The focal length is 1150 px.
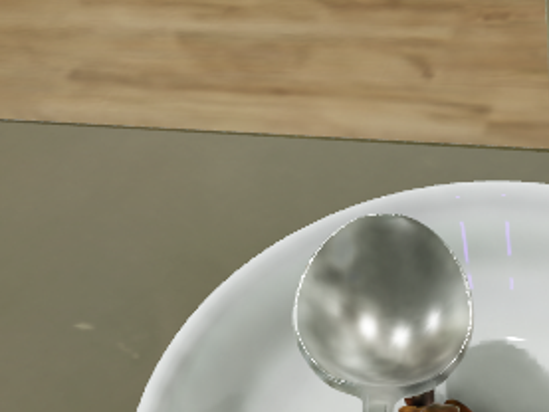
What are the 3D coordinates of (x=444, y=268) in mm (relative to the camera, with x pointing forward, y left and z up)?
(265, -39, -14)

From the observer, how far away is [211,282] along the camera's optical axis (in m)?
0.43

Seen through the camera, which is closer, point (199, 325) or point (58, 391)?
point (199, 325)

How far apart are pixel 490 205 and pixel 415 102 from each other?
173.6 cm

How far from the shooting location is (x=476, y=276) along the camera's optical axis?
33.6cm

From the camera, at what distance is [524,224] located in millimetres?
326

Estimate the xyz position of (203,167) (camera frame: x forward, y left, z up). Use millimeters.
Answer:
(486, 30, 16)

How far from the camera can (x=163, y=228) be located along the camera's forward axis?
461 millimetres

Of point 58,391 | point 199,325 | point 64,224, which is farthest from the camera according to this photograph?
point 64,224

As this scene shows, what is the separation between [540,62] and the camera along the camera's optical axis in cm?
204.7

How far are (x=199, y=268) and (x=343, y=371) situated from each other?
0.20 metres

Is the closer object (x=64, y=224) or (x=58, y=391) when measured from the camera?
(x=58, y=391)

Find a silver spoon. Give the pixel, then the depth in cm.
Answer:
(381, 306), 26.5 cm

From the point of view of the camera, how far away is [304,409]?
0.33 metres

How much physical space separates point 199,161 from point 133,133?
44 mm

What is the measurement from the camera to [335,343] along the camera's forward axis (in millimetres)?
253

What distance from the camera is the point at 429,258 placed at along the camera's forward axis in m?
0.27
